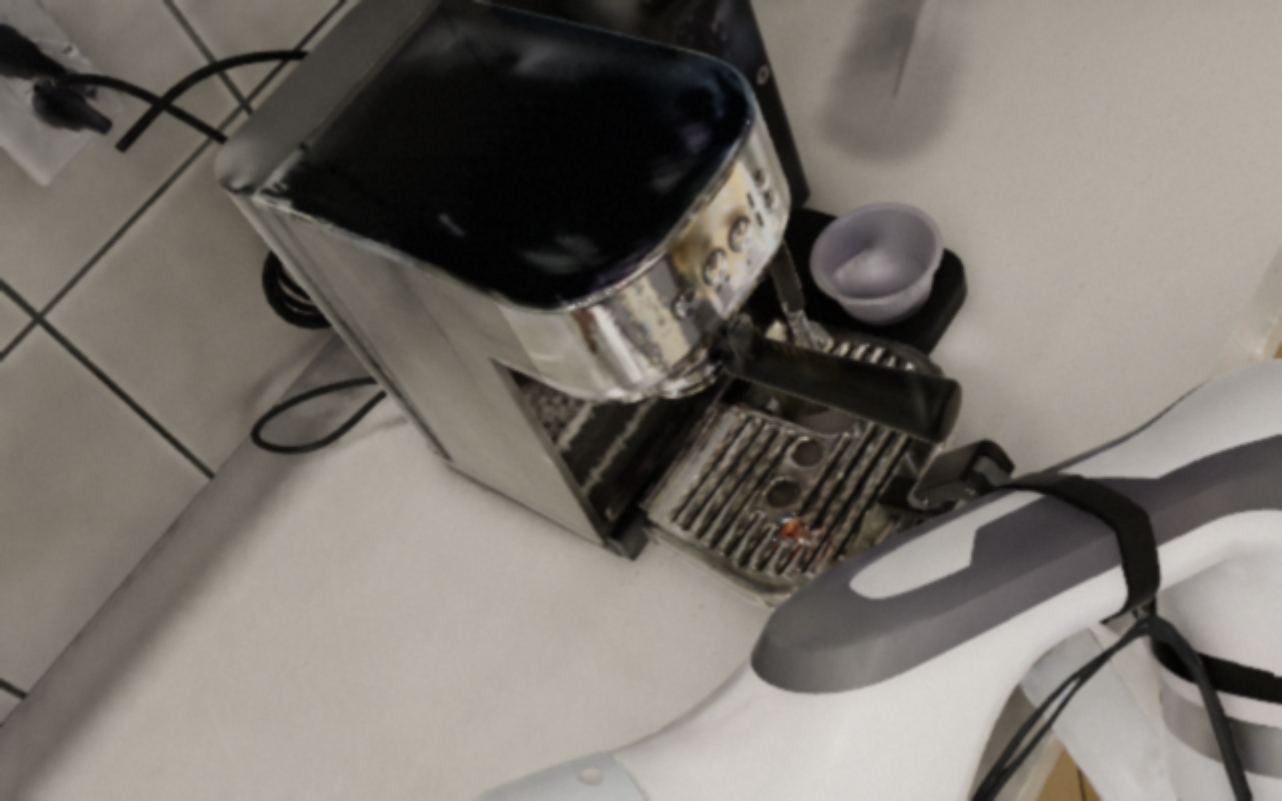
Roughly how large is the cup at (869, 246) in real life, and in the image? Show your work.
True size: about 8.2 cm
Edges: (839, 216), (925, 302)
Size in the image = sqrt((925 - 839)^2 + (302 - 216)^2) = 122 px
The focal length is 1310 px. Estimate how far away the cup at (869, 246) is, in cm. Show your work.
Distance = focal length * true size / size in the image = 1310 * 8.2 / 122 = 88.0 cm
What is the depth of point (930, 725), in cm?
37.6
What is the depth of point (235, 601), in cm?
93.3
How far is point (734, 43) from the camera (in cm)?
83.7
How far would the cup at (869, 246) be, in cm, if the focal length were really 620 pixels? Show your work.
Distance = focal length * true size / size in the image = 620 * 8.2 / 122 = 41.7 cm
